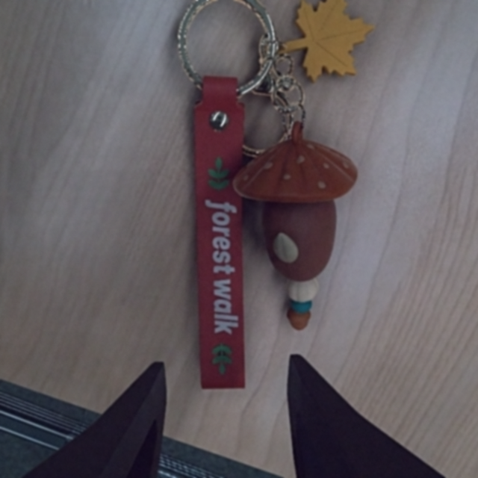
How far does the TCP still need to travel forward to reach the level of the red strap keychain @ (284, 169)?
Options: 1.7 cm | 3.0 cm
1.7 cm
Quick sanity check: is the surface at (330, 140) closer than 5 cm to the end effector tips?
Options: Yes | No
No
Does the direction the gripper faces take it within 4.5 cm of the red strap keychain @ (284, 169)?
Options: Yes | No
No
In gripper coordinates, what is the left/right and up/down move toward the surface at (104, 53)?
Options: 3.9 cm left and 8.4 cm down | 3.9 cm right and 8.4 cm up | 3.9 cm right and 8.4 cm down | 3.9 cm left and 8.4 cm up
3.9 cm left and 8.4 cm up
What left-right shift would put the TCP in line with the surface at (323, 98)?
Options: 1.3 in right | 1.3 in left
1.3 in right
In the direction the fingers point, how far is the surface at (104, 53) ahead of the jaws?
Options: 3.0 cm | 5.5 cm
5.5 cm
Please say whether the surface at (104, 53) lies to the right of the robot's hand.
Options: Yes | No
No
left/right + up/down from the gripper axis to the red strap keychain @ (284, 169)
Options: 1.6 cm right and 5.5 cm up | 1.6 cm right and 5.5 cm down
1.6 cm right and 5.5 cm up
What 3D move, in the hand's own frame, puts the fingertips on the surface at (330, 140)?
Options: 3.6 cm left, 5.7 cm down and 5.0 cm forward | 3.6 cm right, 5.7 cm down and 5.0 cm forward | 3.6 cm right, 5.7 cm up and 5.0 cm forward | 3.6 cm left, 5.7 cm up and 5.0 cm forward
3.6 cm right, 5.7 cm up and 5.0 cm forward
